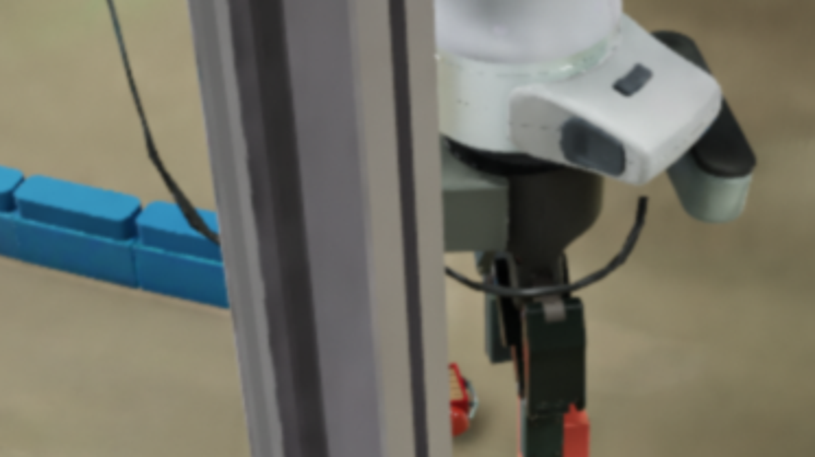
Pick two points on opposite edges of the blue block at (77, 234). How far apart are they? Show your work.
Real size ≈ 6.4 cm
Opposite edges: (69, 273), (88, 186)
Size in pixels = √((88 - 69)² + (273 - 186)²) = 89 px
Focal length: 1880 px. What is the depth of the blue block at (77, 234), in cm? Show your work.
Depth = focal length × real size / size in pixels = 1880 × 6.4 / 89 = 135.2 cm
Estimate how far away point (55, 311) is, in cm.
128.7
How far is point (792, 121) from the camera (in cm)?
135.3
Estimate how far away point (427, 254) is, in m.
0.440
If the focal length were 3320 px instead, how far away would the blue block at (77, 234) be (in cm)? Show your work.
Depth = focal length × real size / size in pixels = 3320 × 6.4 / 89 = 238.7 cm
